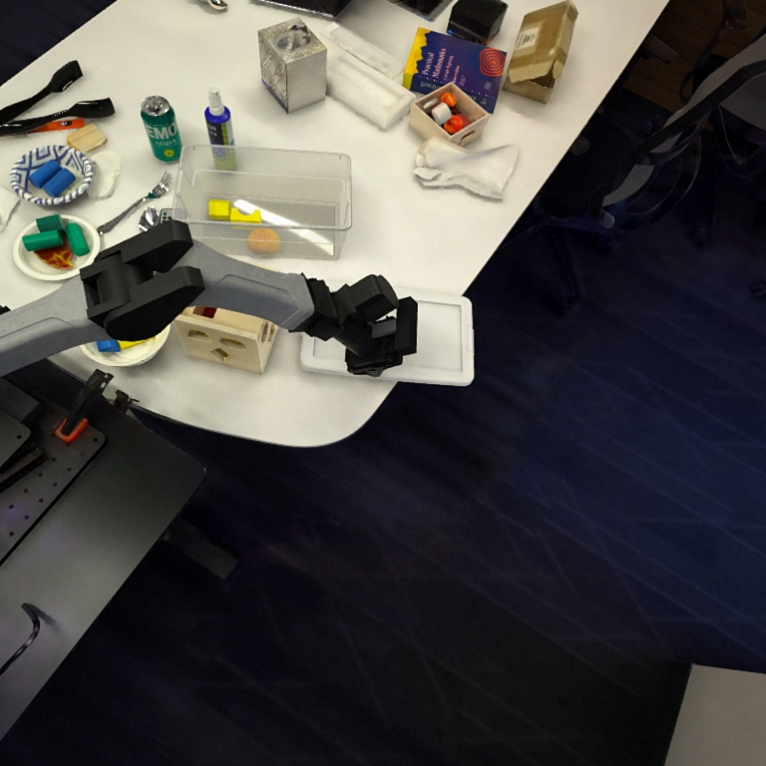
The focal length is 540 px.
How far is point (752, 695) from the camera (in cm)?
129.0
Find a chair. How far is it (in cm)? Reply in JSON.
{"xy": [580, 173], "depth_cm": 174.8}
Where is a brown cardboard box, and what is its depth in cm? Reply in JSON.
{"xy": [524, 70], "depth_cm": 134.3}
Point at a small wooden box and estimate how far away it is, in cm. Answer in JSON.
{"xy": [420, 128], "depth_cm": 128.6}
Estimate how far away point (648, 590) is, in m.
1.696
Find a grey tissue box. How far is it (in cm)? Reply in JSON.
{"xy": [289, 82], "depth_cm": 120.4}
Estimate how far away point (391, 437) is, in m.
1.785
